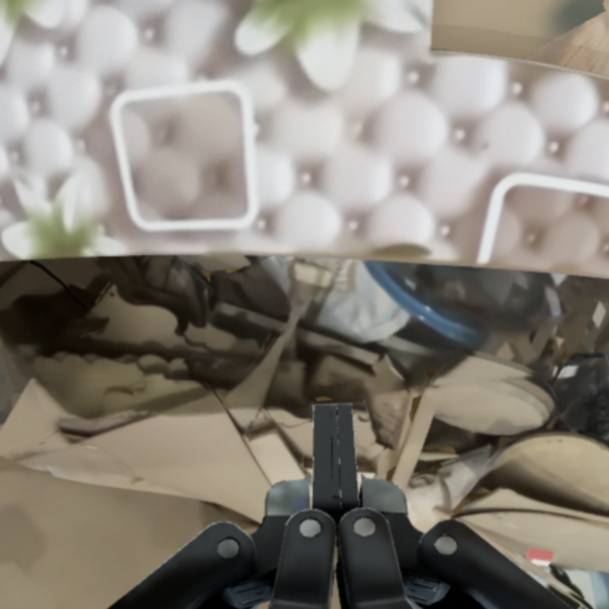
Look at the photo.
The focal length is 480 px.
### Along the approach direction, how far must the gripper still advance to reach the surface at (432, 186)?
5.7 in

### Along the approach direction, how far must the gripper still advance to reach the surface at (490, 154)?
5.5 in

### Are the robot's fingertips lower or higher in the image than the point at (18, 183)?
Lower

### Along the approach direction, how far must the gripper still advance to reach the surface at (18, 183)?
6.3 in

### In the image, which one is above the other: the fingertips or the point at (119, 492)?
The fingertips

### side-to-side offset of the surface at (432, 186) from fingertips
2.2 in to the right

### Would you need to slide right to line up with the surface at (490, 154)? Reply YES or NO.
YES

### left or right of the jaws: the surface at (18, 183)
Left

